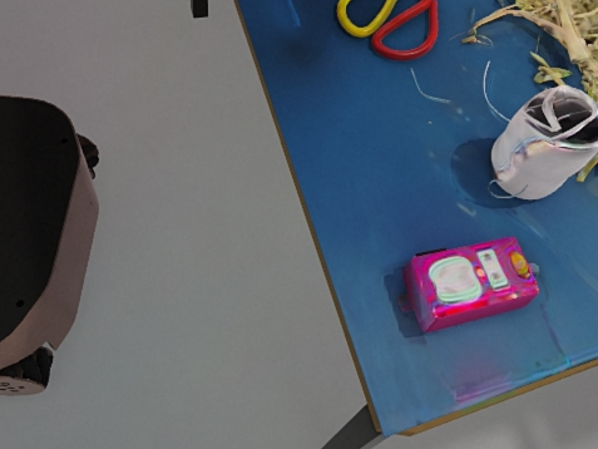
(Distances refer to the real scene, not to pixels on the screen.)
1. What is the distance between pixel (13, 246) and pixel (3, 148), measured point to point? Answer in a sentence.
From pixel (13, 246) to pixel (3, 148) it is 195 mm.
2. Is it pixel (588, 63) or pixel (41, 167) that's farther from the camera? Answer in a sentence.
Measured from the camera, the farther of pixel (588, 63) and pixel (41, 167) is pixel (41, 167).
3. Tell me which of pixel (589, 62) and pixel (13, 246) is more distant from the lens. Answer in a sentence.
For pixel (589, 62) versus pixel (13, 246), the deeper object is pixel (13, 246).
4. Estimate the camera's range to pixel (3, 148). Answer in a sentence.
The estimated depth of pixel (3, 148) from the camera is 1109 mm.
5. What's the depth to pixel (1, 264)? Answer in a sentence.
Pixel (1, 264) sits 1016 mm from the camera.
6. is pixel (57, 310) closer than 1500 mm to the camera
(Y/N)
Y
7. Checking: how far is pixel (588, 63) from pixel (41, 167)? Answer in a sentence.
The real-world distance between pixel (588, 63) and pixel (41, 167) is approximately 908 mm.
